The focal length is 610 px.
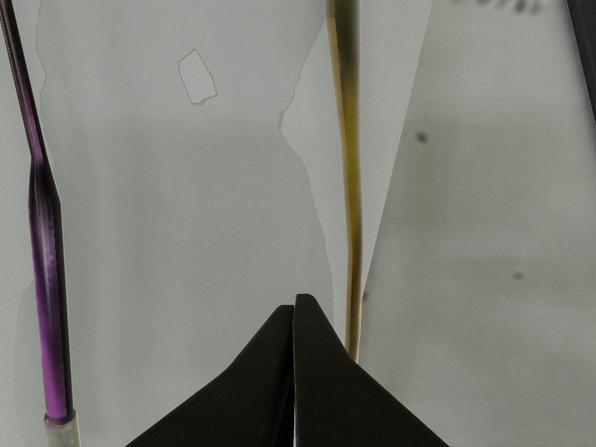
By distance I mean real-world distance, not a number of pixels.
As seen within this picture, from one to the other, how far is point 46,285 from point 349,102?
0.076 metres

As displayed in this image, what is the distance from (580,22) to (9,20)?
107 millimetres

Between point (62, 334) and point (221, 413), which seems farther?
point (62, 334)

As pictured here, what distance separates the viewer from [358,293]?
0.130 meters

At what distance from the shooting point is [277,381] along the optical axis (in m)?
0.083

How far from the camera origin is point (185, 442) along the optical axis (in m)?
0.065

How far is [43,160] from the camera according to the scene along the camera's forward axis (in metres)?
0.121

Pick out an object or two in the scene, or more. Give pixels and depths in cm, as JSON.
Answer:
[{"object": "gold tweezers", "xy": [349, 74], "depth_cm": 10.5}]

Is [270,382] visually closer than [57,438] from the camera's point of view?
Yes

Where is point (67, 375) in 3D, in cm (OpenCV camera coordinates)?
(-5.5, 3.6, 14.6)

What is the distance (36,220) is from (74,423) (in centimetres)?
5.7

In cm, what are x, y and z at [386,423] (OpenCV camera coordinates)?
(0.9, 2.1, 6.3)

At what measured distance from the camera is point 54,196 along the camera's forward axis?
125 mm

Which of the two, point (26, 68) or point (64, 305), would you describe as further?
point (64, 305)

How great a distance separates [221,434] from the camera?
6.6 centimetres

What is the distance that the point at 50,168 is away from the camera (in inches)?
4.85

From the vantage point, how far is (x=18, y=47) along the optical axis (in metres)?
0.112
